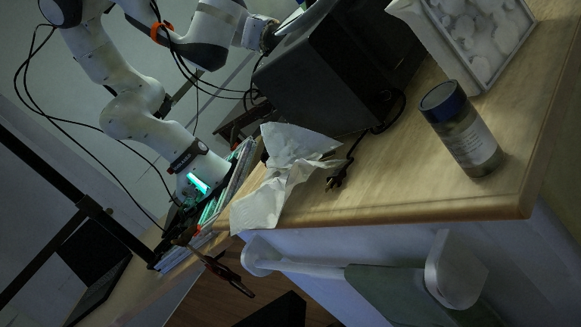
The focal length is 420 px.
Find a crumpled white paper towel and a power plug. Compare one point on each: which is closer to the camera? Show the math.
Crumpled white paper towel: pixel (250, 210), depth ≈ 80.0 cm
Power plug: pixel (338, 179), depth ≈ 67.8 cm
Depths: 67.8 < 80.0
Closer: power plug
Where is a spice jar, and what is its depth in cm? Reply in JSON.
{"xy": [481, 161], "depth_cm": 44.0}
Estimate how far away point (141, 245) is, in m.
1.231
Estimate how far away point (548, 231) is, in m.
0.450
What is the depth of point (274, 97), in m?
0.815
